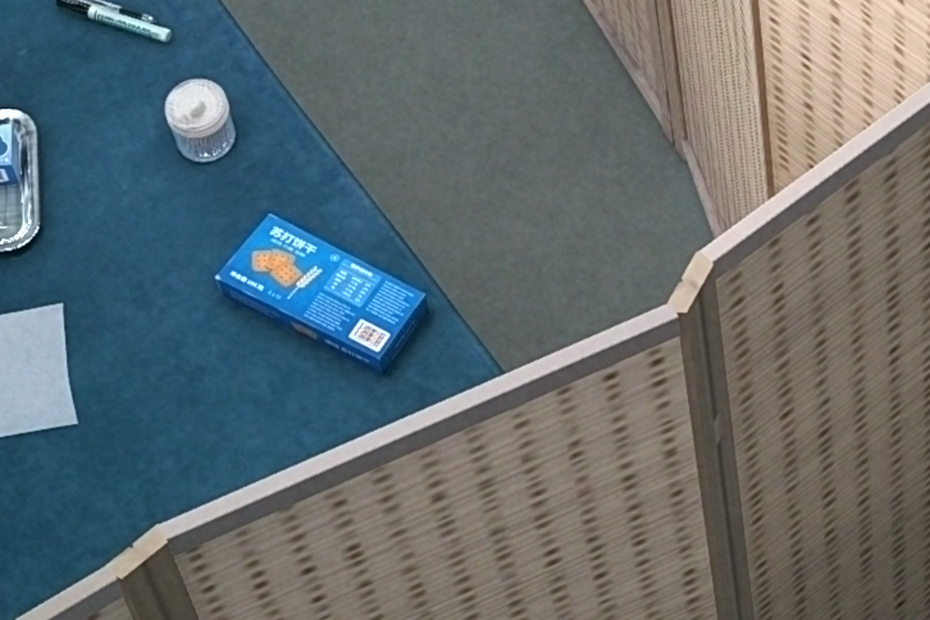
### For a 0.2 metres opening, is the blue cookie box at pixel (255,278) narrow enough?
Yes.

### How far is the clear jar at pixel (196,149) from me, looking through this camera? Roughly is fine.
4.4 metres.

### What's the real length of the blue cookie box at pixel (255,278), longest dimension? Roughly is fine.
0.2 metres.

